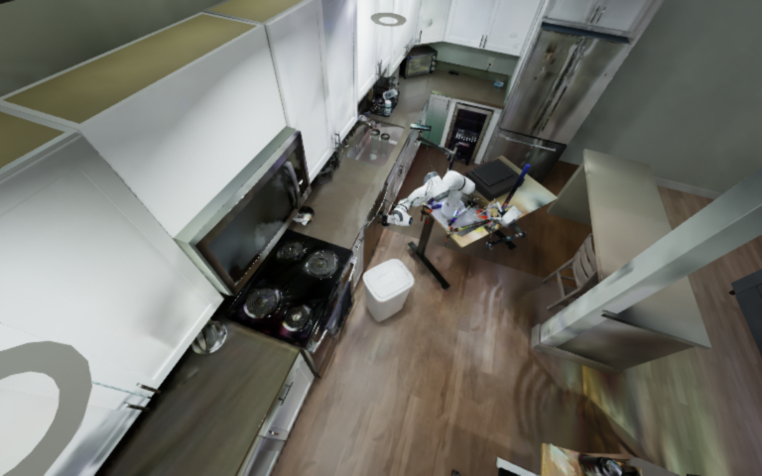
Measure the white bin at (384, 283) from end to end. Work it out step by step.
Actual span ≈ 39.4 cm
Opposite edges: (368, 290), (408, 270)
Span in pixels = √((408 − 368)² + (290 − 270)²) = 45 px
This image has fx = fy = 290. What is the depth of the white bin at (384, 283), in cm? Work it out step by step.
Depth = focal length × actual span ÷ span in pixels = 290 × 39.4 ÷ 45 = 253.9 cm
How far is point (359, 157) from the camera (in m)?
3.178
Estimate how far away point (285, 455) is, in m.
2.149
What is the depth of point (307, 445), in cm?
219.1
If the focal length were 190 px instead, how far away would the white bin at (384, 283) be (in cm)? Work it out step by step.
Depth = focal length × actual span ÷ span in pixels = 190 × 39.4 ÷ 45 = 166.4 cm
